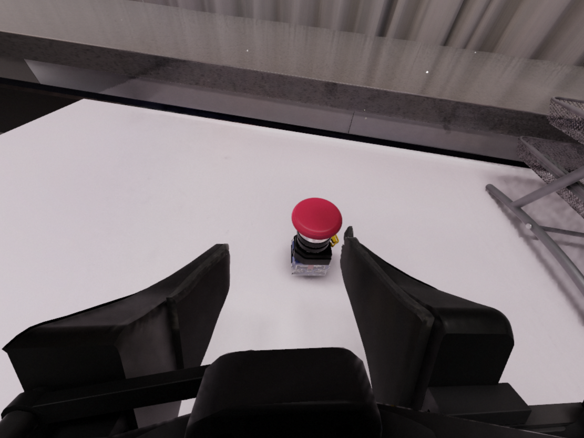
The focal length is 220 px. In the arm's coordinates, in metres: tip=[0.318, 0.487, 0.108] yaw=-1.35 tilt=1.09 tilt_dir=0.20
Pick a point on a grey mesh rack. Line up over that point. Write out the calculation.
Grey mesh rack: at (582, 173)
Spot straight below the gripper: (280, 307)
Offset right in the image ≈ 0.294 m
Offset up in the image ≈ 0.092 m
Image right, in the arm's axes = (cos(yaw), sin(yaw)) = (cos(-1.35), sin(-1.35)) = (0.219, -0.976)
Image up, in the arm's axes = (-sin(yaw), cos(yaw)) = (0.976, 0.219)
Move = offset right · image right + offset up · image up = 0.294 · (0.219, -0.976) + 0.092 · (0.976, 0.219) = (0.154, -0.267) m
Target = tip + move = (0.318, 0.487) + (0.154, -0.267) = (0.472, 0.220) m
Length of the move = √(0.154² + (-0.267)²) = 0.308 m
Lined up before moving (within 0.02 m)? 0.308 ≥ 0.02, so no
